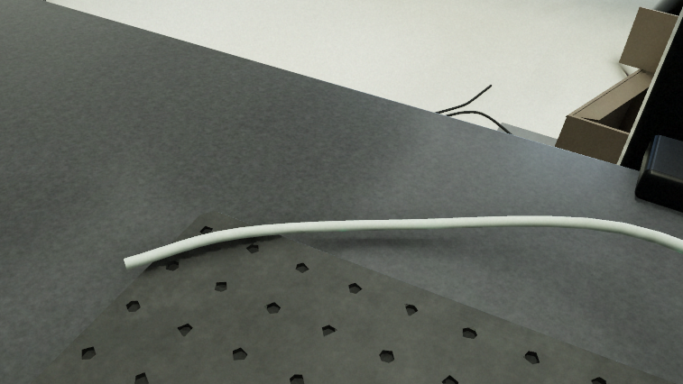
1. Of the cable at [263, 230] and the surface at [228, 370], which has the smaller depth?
The surface at [228, 370]
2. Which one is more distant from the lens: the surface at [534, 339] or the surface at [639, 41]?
The surface at [639, 41]
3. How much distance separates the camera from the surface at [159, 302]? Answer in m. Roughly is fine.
Roughly 0.25 m
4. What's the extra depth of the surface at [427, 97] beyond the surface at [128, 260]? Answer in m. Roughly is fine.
Roughly 1.52 m
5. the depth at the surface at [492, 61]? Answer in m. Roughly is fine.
Roughly 1.97 m
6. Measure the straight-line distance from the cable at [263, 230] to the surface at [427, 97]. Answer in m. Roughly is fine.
Roughly 1.56 m
